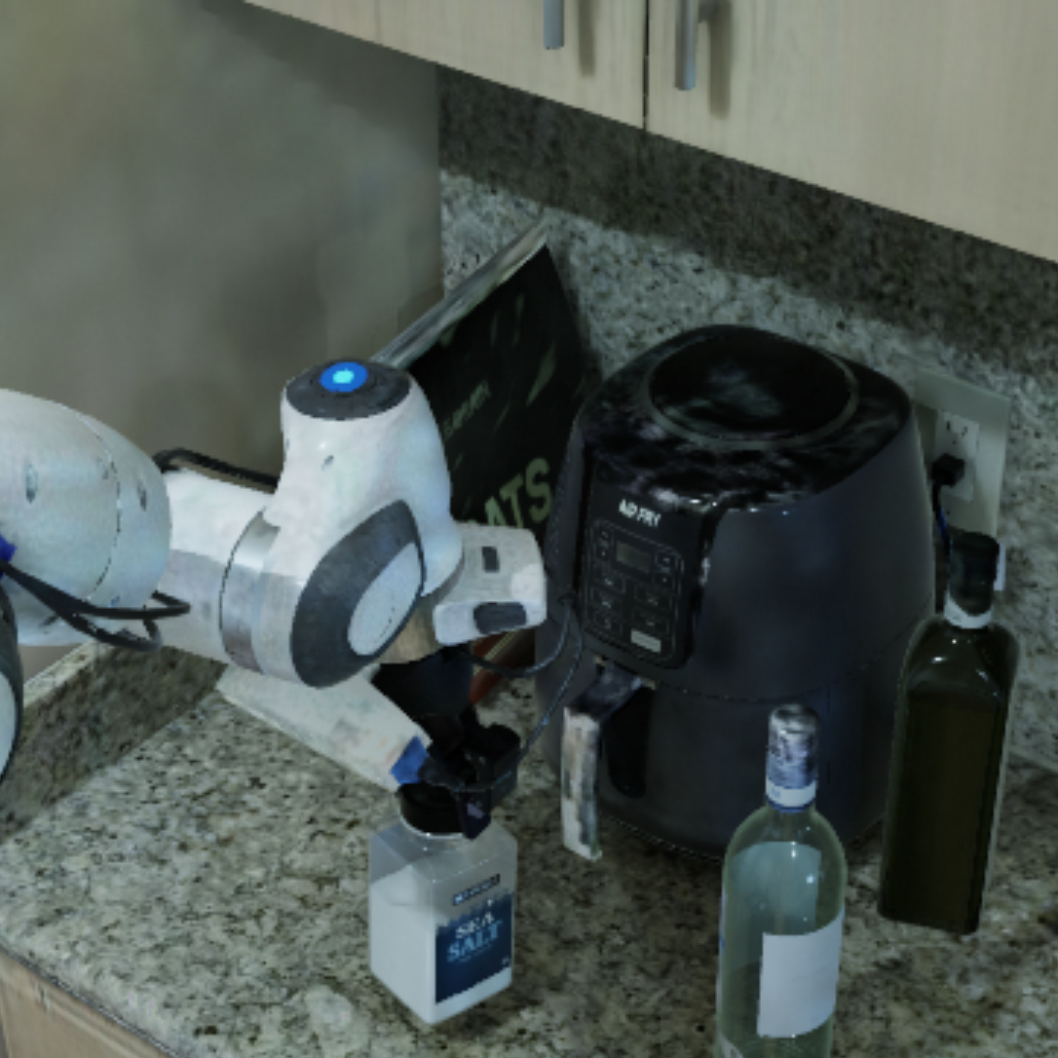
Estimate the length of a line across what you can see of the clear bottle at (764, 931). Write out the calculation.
Real span ≈ 7.5 cm
Edges: (719, 928), (841, 938)
Span in the image = sqrt((841 - 719)^2 + (938 - 928)^2) = 122 px
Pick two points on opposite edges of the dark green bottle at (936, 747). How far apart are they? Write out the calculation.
Real span ≈ 7.5 cm
Edges: (894, 741), (1008, 757)
Span in the image = sqrt((1008 - 894)^2 + (757 - 741)^2) = 115 px
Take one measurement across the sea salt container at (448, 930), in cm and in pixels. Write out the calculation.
Real span ≈ 9.7 cm
Edges: (368, 917), (514, 917)
Span in the image = 514 - 368 = 146 px
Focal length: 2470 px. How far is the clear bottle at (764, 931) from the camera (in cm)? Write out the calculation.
Depth = focal length * real span / span in the image = 2470 * 7.5 / 122 = 151.8 cm
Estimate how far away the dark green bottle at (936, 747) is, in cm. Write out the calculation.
Depth = focal length * real span / span in the image = 2470 * 7.5 / 115 = 161.1 cm
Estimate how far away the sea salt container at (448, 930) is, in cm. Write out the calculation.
Depth = focal length * real span / span in the image = 2470 * 9.7 / 146 = 164.1 cm
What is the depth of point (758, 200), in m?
1.785
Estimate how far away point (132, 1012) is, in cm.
169.8
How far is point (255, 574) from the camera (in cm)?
129.4
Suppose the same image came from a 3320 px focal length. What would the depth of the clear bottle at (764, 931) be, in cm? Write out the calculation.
Depth = focal length * real span / span in the image = 3320 * 7.5 / 122 = 204.1 cm
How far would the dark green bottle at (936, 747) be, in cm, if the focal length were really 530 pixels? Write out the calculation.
Depth = focal length * real span / span in the image = 530 * 7.5 / 115 = 34.6 cm
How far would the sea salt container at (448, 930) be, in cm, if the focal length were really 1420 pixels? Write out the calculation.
Depth = focal length * real span / span in the image = 1420 * 9.7 / 146 = 94.3 cm
